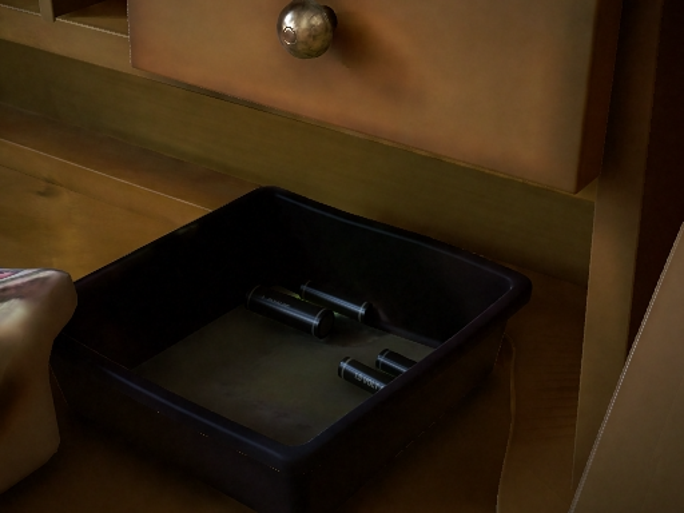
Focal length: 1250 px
What's the range from the camera to the battery at pixel <357, 313>? Answer: 0.627 meters.
Can you measure the spot at pixel <213, 254> to the battery at pixel <357, 313>? Answer: They're about 0.079 meters apart.
Which sits further from the lens, the spot at pixel <651, 356> or the spot at pixel <197, 338>? Answer: It's the spot at pixel <197, 338>.
Quick one: depth of the spot at pixel <429, 239>? Answer: 0.597 meters.
distance from camera to the spot at pixel <88, 305>? Answer: It's about 0.577 meters away.
Would you say the spot at pixel <246, 398> sits under 0.8 meters away from the camera? Answer yes or no. Answer: yes
From the camera, how far is the spot at pixel <213, 254>? Answer: About 0.634 meters.
In this picture, how far from the camera is the spot at pixel <210, 349>? Answer: Roughly 0.614 meters from the viewpoint.
